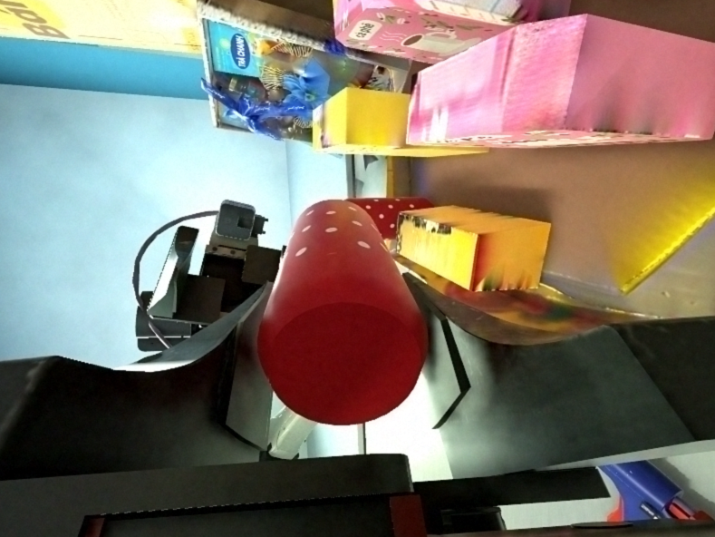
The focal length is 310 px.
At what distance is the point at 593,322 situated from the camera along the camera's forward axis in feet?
0.852

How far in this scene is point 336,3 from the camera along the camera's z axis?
266 mm

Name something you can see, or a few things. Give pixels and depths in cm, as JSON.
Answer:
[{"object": "red polka-dot cylinder", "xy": [352, 330], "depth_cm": 9.3}, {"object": "pink box", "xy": [595, 60], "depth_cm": 13.7}]

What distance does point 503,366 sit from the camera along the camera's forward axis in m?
0.066

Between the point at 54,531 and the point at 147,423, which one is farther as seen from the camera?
the point at 147,423

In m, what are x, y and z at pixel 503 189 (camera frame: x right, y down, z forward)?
(0.147, -0.084, 0.326)

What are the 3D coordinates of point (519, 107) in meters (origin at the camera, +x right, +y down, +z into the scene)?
(0.074, -0.075, 0.145)

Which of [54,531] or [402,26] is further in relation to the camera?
[402,26]

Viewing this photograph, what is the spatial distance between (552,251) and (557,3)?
193 mm

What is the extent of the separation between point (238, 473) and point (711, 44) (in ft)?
0.867

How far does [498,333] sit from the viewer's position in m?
0.077

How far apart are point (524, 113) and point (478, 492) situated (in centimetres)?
15.0

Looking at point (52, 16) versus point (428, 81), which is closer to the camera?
point (428, 81)

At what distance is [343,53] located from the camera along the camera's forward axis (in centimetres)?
47.3

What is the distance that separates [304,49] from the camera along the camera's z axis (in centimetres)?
47.4

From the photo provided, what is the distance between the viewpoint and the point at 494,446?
0.077 metres

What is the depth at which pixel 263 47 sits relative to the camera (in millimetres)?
477

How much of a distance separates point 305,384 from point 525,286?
0.848ft
